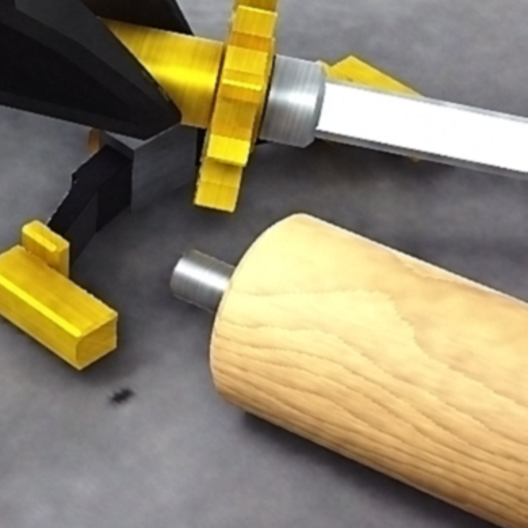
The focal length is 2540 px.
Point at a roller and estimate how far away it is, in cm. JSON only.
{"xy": [454, 383], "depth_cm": 45.6}
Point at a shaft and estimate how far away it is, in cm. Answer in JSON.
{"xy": [213, 80], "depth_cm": 50.9}
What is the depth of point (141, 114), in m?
0.507
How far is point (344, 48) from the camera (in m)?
0.606
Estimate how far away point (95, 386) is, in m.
0.508
